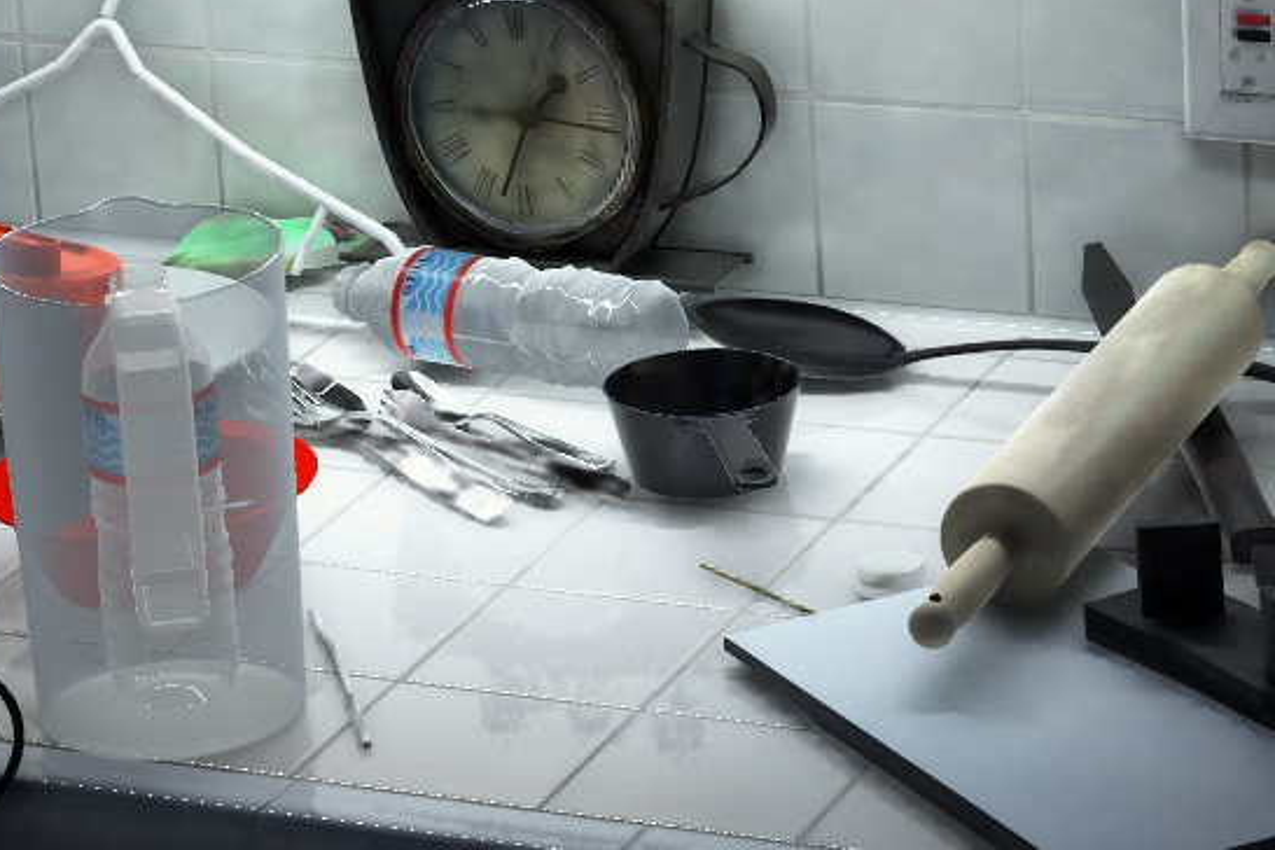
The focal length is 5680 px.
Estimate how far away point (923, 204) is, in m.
2.782
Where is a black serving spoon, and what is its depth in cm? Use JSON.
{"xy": [825, 330], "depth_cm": 275.7}
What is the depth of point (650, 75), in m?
2.769
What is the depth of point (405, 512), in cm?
259.9
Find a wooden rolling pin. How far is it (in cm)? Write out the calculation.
Position in the image: (1203, 337)
Endpoints: (1046, 398), (1142, 487)
Size in pixels = √((1142 - 1046)² + (487 - 398)²) = 131 px
True size ≈ 5.8 cm
Depth = focal length · true size / size in pixels = 5680 · 5.8 / 131 = 251.5 cm
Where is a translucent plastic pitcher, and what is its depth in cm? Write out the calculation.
Position in the image: (164, 535)
Endpoints: (129, 196), (157, 760)
Size in pixels = √((157 - 129)² + (760 - 196)²) = 565 px
True size ≈ 24.2 cm
Depth = focal length · true size / size in pixels = 5680 · 24.2 / 565 = 243.3 cm
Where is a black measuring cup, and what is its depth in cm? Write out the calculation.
Position in the image: (664, 407)
Endpoints: (614, 423), (791, 423)
Size in pixels = 791 - 614 = 177 px
True size ≈ 8.1 cm
Depth = focal length · true size / size in pixels = 5680 · 8.1 / 177 = 259.9 cm
